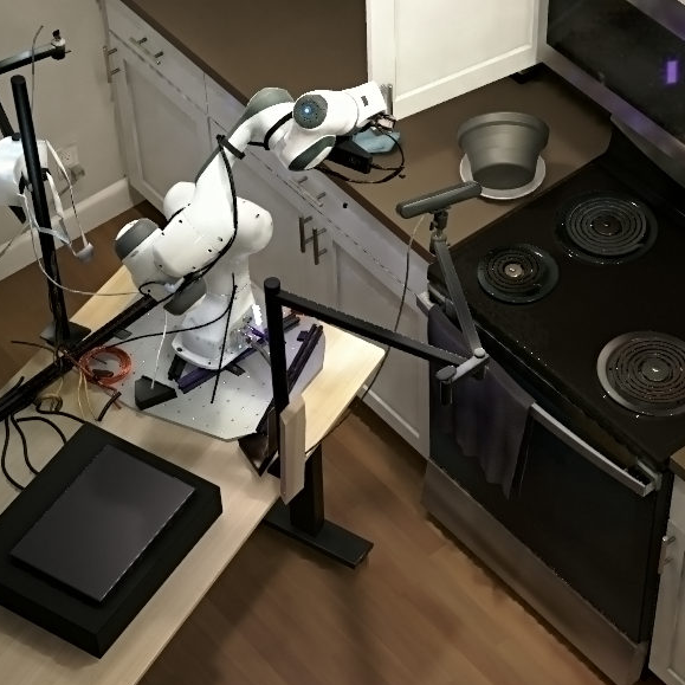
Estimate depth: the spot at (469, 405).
The camera is 498 centimeters from the spot at (469, 405).
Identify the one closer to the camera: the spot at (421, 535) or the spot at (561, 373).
The spot at (561, 373), it seems.
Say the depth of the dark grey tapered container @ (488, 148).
The depth is 500 centimeters.
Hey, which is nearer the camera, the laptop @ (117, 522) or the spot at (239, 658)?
Pretty sure it's the laptop @ (117, 522).
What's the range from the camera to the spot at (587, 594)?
It's 517 centimeters away.
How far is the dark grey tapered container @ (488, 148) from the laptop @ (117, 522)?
~125 centimeters
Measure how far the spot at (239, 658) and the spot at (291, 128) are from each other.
165 centimeters
